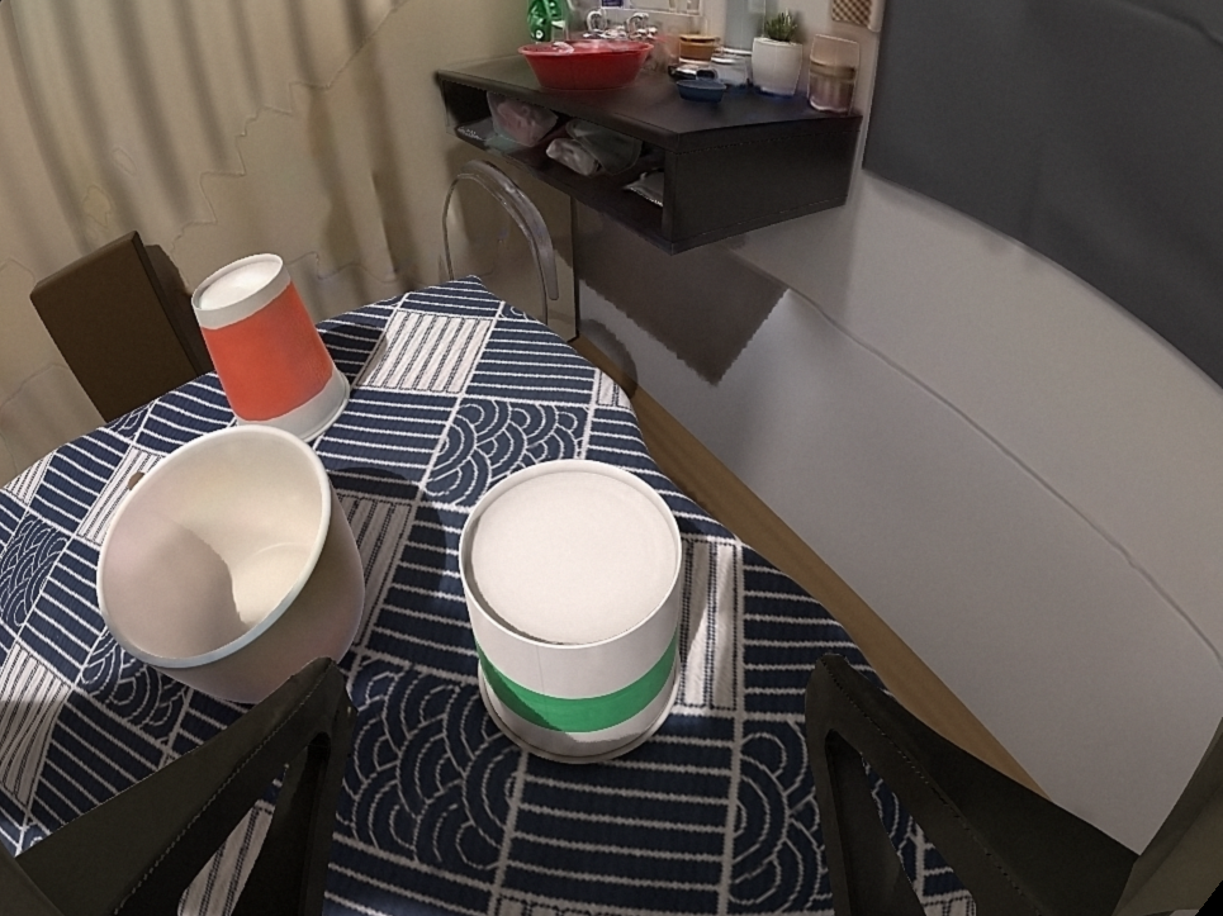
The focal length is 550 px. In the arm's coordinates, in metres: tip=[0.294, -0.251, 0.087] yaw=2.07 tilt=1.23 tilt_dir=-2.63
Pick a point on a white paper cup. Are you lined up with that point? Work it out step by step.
White paper cup: at (551, 584)
Going straight down, the gripper lands at: (585, 772)
Gap right in the image ≈ -0.006 m
Gap up in the image ≈ 0.032 m
Image right, in the arm's axes = (cos(yaw), sin(yaw)) = (cos(2.07), sin(2.07)) = (-0.479, 0.878)
Image up, in the arm's axes = (-sin(yaw), cos(yaw)) = (-0.878, -0.479)
Move = gap right · image right + gap up · image up = -0.006 · (-0.479, 0.878) + 0.032 · (-0.878, -0.479) = (-0.025, -0.021) m
New position = tip + move = (0.294, -0.251) + (-0.025, -0.021) = (0.269, -0.272) m
Length of the move = √((-0.025)² + (-0.021)²) = 0.033 m
Lined up (within 0.02 m)? 0.033 ≥ 0.02, so no
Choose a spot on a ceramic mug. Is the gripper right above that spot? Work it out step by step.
Ceramic mug: at (271, 551)
Going straight down, the gripper lands at: (585, 772)
Gap right in the image ≈ -0.146 m
Gap up in the image ≈ 0.087 m
Image right, in the arm's axes = (cos(yaw), sin(yaw)) = (cos(2.07), sin(2.07)) = (-0.479, 0.878)
Image up, in the arm's axes = (-sin(yaw), cos(yaw)) = (-0.878, -0.479)
Move = gap right · image right + gap up · image up = -0.146 · (-0.479, 0.878) + 0.087 · (-0.878, -0.479) = (-0.006, -0.170) m
New position = tip + move = (0.294, -0.251) + (-0.006, -0.170) = (0.288, -0.421) m
Length of the move = √((-0.006)² + (-0.170)²) = 0.170 m
Lined up (within 0.02 m)? 0.170 ≥ 0.02, so no
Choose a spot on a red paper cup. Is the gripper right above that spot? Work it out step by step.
Red paper cup: at (294, 374)
Going straight down, the gripper lands at: (585, 772)
Gap right in the image ≈ -0.150 m
Gap up in the image ≈ 0.173 m
Image right, in the arm's axes = (cos(yaw), sin(yaw)) = (cos(2.07), sin(2.07)) = (-0.479, 0.878)
Image up, in the arm's axes = (-sin(yaw), cos(yaw)) = (-0.878, -0.479)
Move = gap right · image right + gap up · image up = -0.150 · (-0.479, 0.878) + 0.173 · (-0.878, -0.479) = (-0.080, -0.215) m
New position = tip + move = (0.294, -0.251) + (-0.080, -0.215) = (0.214, -0.466) m
Length of the move = √((-0.080)² + (-0.215)²) = 0.229 m
Lined up (within 0.02 m)? 0.229 ≥ 0.02, so no
